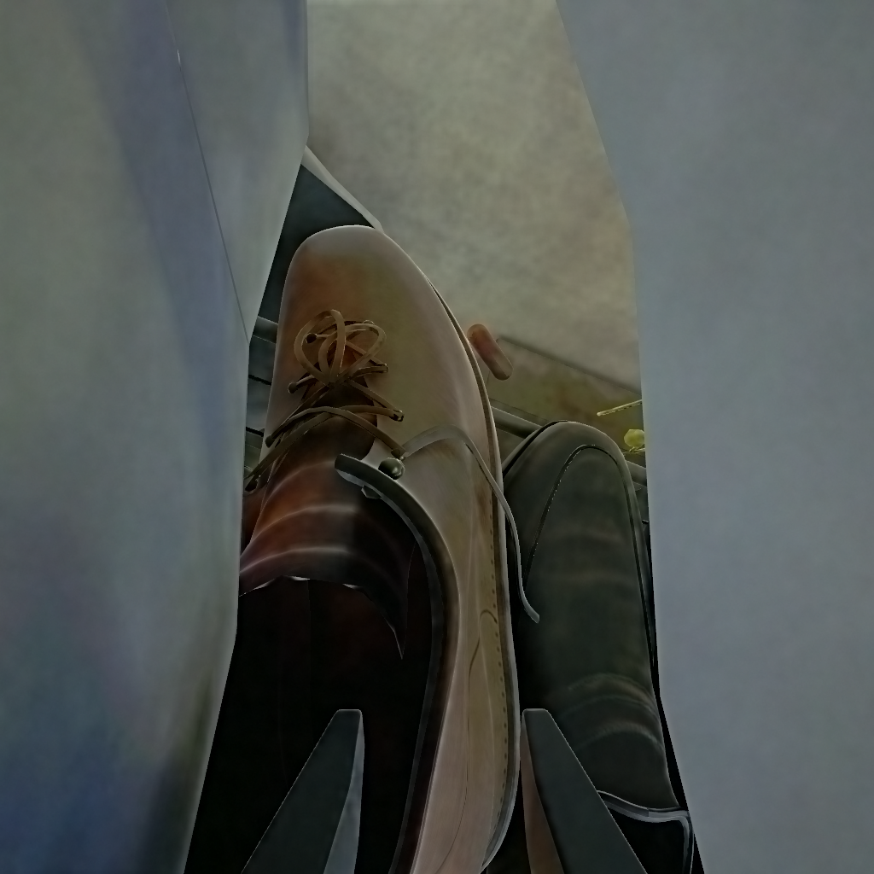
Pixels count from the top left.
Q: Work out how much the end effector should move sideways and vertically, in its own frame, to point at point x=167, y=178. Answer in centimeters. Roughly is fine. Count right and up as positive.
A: -4, +8
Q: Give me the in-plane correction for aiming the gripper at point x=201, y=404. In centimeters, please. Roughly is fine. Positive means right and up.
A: -4, +5
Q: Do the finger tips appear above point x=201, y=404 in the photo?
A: no
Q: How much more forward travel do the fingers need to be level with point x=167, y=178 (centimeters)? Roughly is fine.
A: 2
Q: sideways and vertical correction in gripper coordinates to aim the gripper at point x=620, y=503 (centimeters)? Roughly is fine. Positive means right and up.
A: +9, -11
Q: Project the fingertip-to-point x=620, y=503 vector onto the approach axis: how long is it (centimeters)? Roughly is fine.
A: 20
